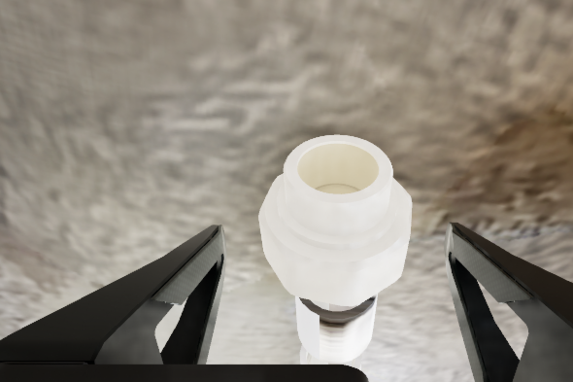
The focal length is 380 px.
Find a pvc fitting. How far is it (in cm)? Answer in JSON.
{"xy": [355, 335], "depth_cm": 19.6}
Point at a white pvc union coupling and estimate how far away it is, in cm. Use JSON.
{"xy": [341, 234], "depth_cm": 13.7}
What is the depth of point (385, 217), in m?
0.14
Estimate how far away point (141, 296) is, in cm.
9.1
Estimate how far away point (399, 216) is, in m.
0.15
